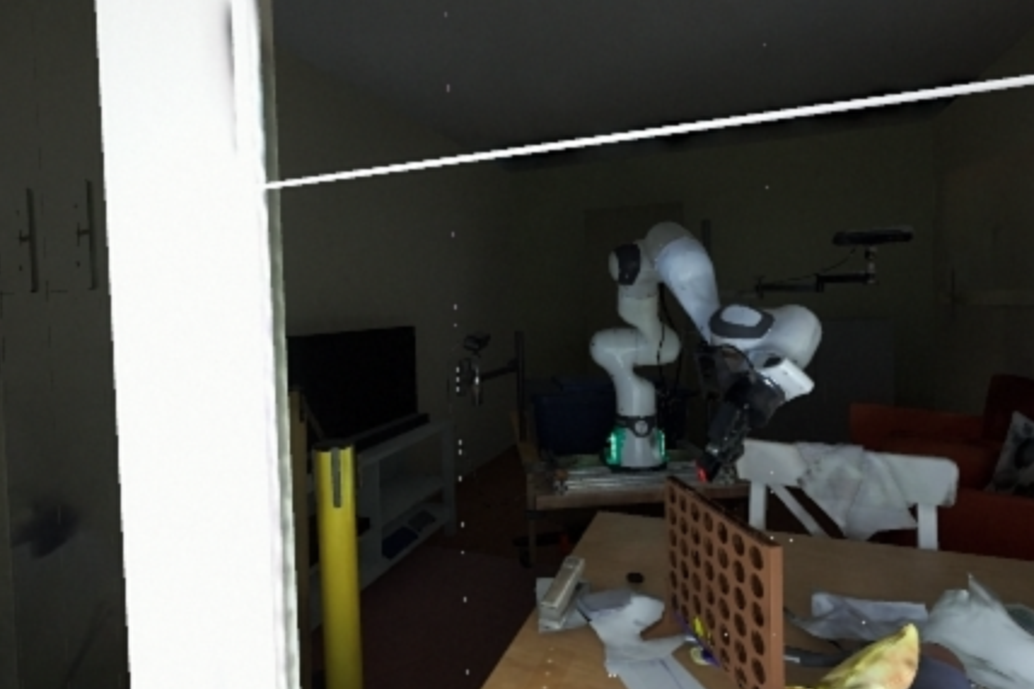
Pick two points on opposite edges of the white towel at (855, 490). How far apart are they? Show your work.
Real span ≈ 18.3 cm
Endpoints: (850, 444), (860, 531)
Span in pixels = √((860 - 850)² + (531 - 444)²) = 88 px
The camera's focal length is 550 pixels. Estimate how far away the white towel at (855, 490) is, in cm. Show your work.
Distance = focal length × real span / span in pixels = 550 × 18.3 / 88 = 114.4 cm
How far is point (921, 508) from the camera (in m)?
1.143
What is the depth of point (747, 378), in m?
0.900
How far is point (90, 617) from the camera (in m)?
1.711
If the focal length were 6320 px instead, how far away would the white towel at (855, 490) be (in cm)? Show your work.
Distance = focal length × real span / span in pixels = 6320 × 18.3 / 88 = 1314.3 cm
